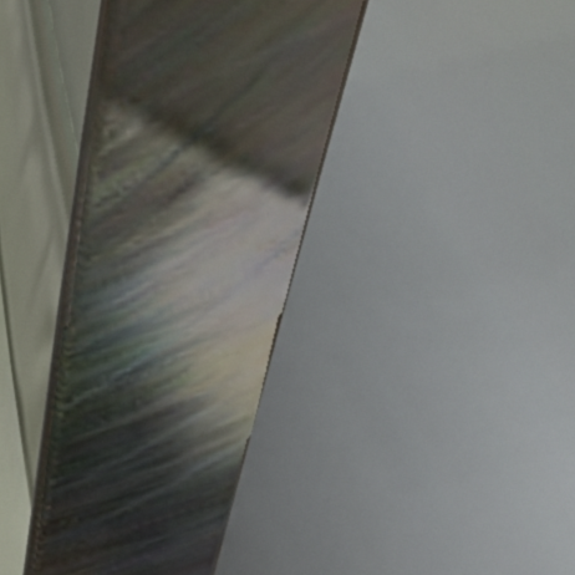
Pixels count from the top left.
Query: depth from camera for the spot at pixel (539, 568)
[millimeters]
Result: 324 millimeters
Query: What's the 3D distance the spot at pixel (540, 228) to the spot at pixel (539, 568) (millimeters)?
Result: 109 millimeters
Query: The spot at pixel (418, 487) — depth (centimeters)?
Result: 34.1 centimeters
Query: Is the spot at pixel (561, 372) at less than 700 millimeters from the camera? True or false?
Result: True
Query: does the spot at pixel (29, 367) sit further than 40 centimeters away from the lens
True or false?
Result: False
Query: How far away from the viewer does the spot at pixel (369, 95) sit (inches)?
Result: 17.6 inches
